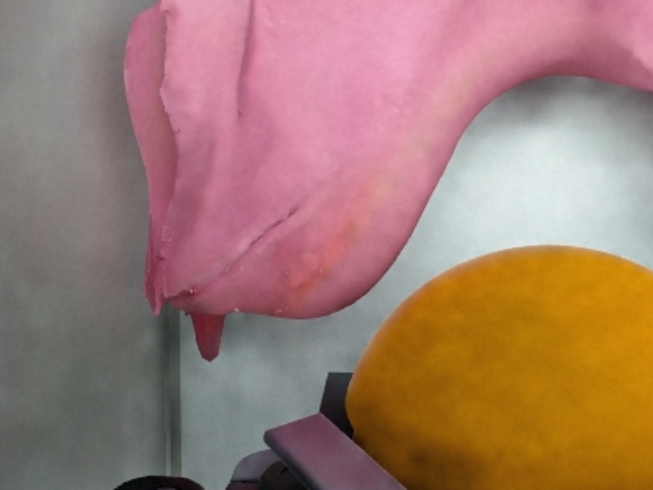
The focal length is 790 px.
which one closer to camera, the spot at pixel (370,252) or the spot at pixel (141,374)?
The spot at pixel (370,252) is in front.
which one closer to camera, the spot at pixel (276,277) or the spot at pixel (279,435)?
The spot at pixel (279,435) is in front.
what is distance of the pink cloth at (274,111) to the camera
Estimated at 15.1 cm.
How far back from the lens is the spot at pixel (547,43)?
Close to 15.3 cm.
